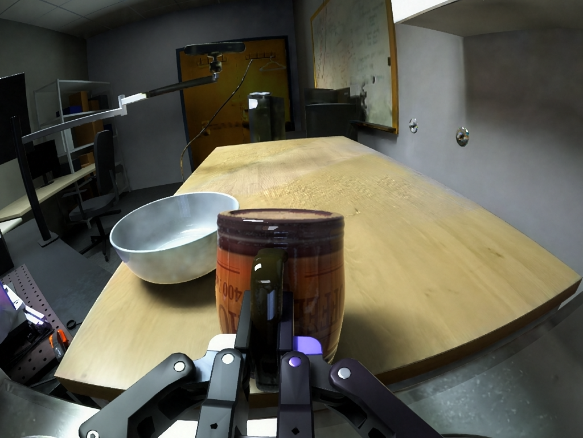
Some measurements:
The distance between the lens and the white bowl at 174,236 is 389 millimeters.
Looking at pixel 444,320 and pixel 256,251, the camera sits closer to pixel 256,251.
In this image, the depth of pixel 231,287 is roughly 150 millimeters.
